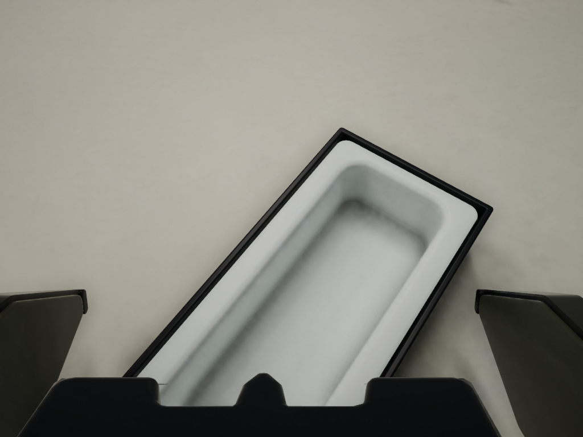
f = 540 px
Please estimate how far the point at [357, 236] lies ahead of the gripper tips along its pointing axis.

Approx. 30 millimeters

In order to align with the point at [237, 259], should the arm translate left or right?

Left

Q: in the end effector's frame, how should the end effector translate to align with the point at [376, 153]?

26 millimeters right, then 28 millimeters up

